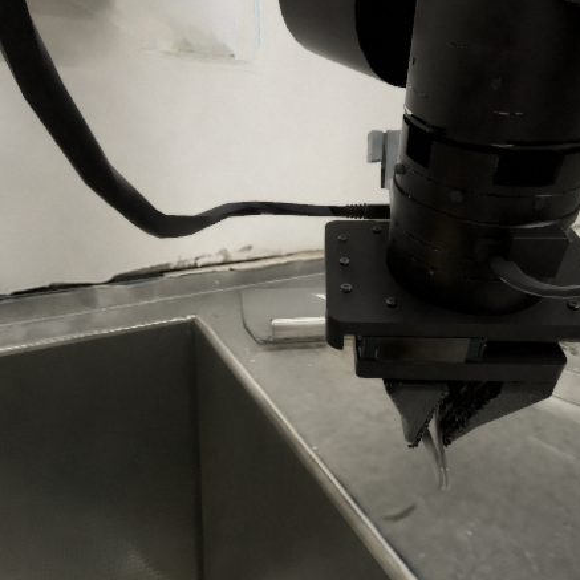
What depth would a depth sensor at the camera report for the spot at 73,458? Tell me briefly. Close to 43.2 cm.
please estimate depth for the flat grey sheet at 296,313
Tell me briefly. Approximately 44.3 cm.
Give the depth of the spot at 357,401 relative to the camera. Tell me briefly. The depth is 32.2 cm.
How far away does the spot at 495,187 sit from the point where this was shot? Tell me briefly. 12.5 cm.
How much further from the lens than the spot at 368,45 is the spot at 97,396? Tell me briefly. 27.0 cm, approximately.
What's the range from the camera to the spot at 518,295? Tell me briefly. About 14.8 cm.
